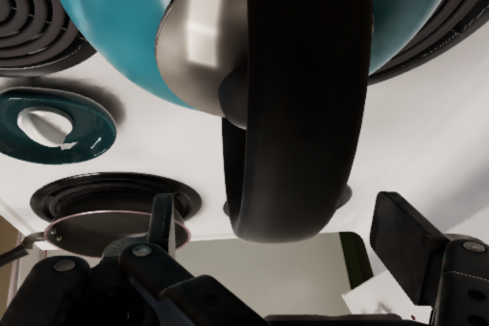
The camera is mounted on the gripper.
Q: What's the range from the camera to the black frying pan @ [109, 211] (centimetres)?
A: It's about 56.3 centimetres away.
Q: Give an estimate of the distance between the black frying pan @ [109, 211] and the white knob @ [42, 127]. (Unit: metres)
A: ~0.170 metres
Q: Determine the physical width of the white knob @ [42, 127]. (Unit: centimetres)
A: That'd be about 4.9 centimetres.
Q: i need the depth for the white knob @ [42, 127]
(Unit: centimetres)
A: It's 42.2 centimetres away.
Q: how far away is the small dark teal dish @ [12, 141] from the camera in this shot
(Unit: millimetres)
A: The depth is 463 millimetres.
